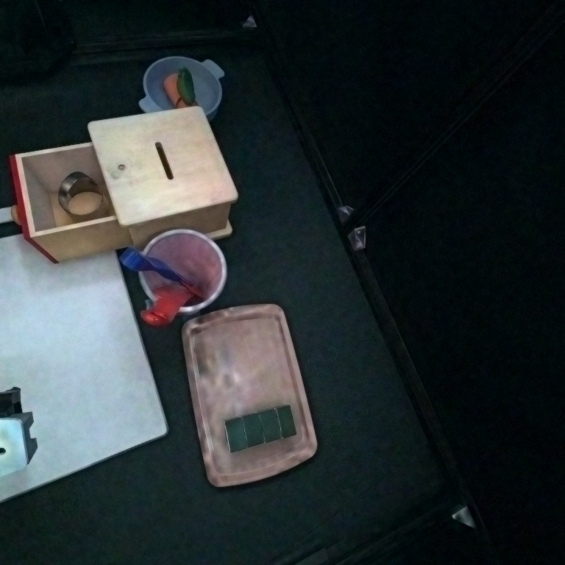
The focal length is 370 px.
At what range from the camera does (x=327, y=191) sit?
632mm

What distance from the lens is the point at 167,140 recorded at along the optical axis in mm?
482

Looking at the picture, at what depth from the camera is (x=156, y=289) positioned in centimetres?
44.8

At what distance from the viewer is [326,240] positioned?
2.047ft

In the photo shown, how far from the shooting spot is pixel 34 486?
0.43 metres

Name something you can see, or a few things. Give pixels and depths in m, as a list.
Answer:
- red utensil (159, 315): 0.361 m
- sushi slice (265, 421): 0.474 m

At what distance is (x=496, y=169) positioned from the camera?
365 millimetres

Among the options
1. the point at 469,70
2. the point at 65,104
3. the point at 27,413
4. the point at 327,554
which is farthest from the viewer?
the point at 65,104

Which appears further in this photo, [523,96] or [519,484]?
[519,484]

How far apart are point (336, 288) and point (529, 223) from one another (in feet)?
0.98

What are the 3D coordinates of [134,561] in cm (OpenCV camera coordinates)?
(-17.3, 32.5, 43.2)

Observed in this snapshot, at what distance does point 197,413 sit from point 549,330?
1.345ft

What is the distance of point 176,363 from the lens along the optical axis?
50.9 centimetres

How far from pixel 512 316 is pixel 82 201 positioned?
1.872 feet

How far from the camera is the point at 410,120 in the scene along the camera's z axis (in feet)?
1.47

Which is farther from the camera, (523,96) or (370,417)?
(370,417)

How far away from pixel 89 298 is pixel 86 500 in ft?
0.81

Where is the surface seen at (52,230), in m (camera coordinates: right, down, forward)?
(-0.267, -0.060, 0.431)
